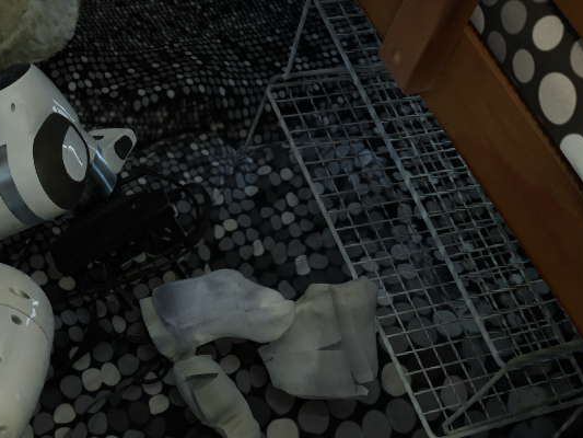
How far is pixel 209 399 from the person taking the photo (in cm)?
144.6

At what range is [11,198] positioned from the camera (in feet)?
4.072

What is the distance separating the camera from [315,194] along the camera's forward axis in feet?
5.274

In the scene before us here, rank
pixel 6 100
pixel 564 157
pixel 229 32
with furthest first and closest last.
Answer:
1. pixel 229 32
2. pixel 6 100
3. pixel 564 157

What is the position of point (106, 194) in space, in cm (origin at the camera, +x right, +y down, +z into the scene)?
(-20.8, -2.8, 137.7)

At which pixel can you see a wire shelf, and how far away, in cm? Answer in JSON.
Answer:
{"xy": [531, 359], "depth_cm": 131.6}

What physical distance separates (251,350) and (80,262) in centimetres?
33.7

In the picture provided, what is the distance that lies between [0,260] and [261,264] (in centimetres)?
35.4

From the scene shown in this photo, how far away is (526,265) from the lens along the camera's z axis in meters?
1.831

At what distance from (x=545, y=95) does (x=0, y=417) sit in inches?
19.66

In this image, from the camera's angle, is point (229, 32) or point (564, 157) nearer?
point (564, 157)

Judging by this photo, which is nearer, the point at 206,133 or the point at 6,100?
the point at 6,100

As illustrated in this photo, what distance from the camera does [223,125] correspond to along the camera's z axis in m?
1.835

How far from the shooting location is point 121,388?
152.9 cm

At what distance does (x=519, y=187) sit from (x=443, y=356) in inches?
28.03

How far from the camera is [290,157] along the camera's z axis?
1832mm

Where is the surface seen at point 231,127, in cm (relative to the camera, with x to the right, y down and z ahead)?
(-9.1, -13.8, 184.5)

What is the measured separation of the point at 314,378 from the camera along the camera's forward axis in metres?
1.465

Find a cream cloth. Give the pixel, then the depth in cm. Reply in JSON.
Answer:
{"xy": [333, 315], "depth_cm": 143.5}
